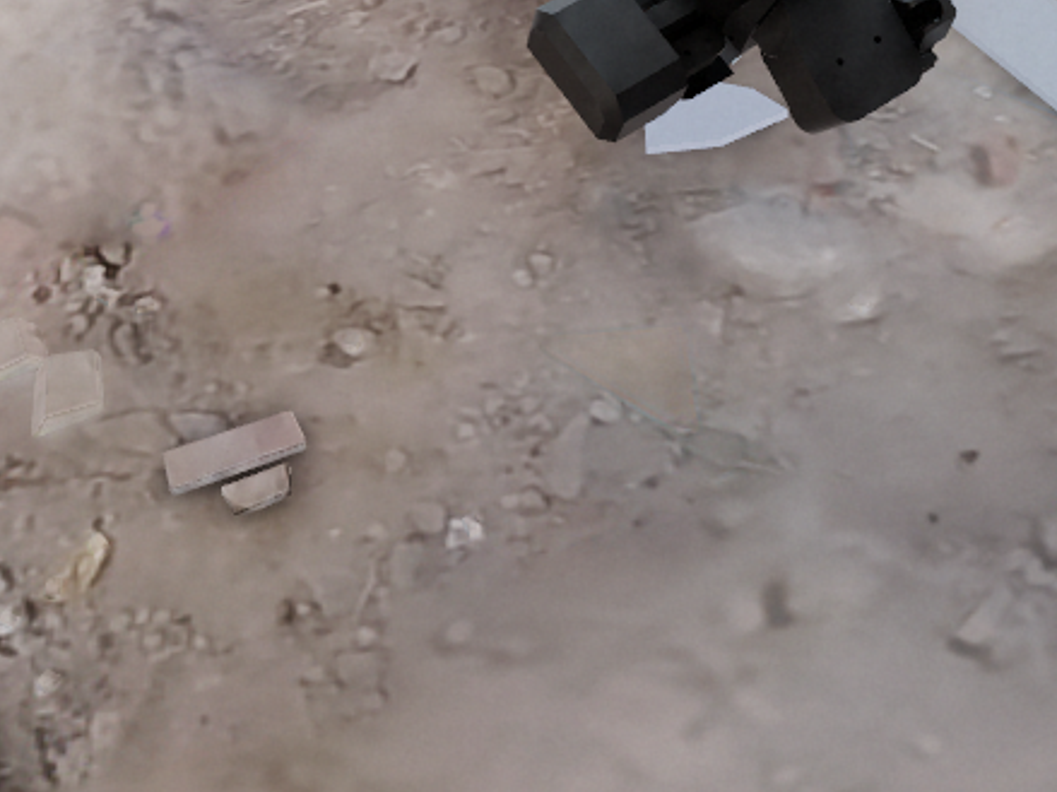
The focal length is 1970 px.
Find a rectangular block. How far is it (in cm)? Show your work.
Position in the image: (266, 439)
Opposite edges: (166, 475), (300, 430)
Size in the image = √((300 - 166)² + (475 - 430)²) = 141 px
Real size ≈ 6.0 cm
Depth = focal length · real size / size in the image = 1970 · 6.0 / 141 = 83.8 cm
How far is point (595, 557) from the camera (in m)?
0.79
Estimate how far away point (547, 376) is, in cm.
85.6
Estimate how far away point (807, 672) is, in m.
0.75
